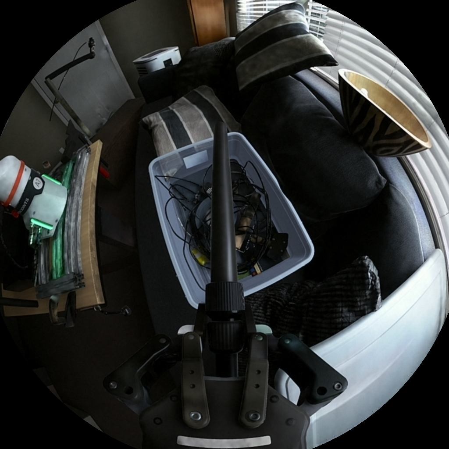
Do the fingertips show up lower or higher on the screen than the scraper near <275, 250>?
Lower
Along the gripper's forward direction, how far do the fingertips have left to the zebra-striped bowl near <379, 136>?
Around 13.0 cm
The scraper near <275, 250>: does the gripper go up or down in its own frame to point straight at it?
Down
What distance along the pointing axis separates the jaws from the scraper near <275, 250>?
Around 38.3 cm
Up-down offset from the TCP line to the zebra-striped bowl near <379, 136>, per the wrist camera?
Up by 24.9 cm
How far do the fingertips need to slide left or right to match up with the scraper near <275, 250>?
Right by 17.0 cm
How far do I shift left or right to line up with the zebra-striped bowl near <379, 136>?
Right by 33.7 cm
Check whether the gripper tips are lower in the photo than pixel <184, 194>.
Yes
